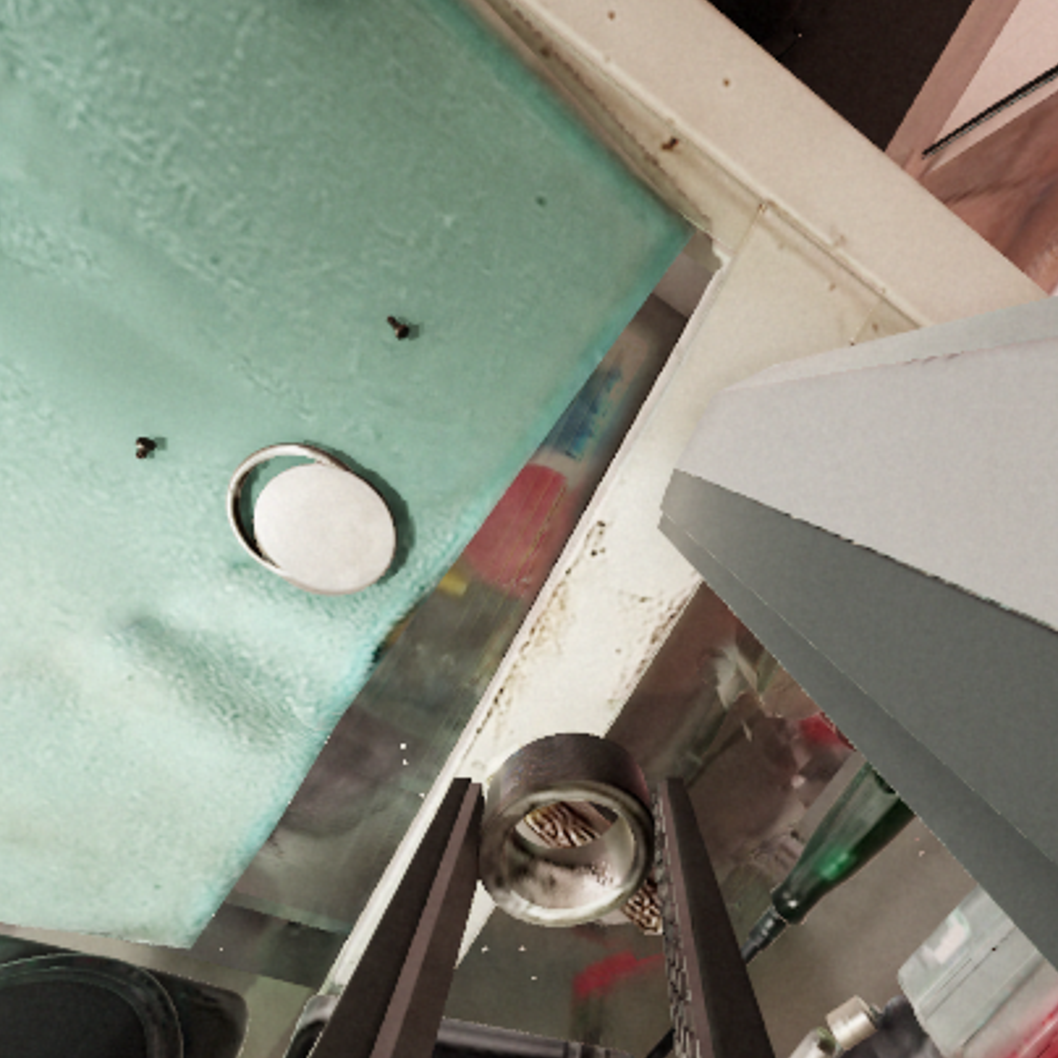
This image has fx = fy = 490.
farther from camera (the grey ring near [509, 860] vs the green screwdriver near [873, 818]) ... green screwdriver
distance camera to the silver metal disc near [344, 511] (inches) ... 5
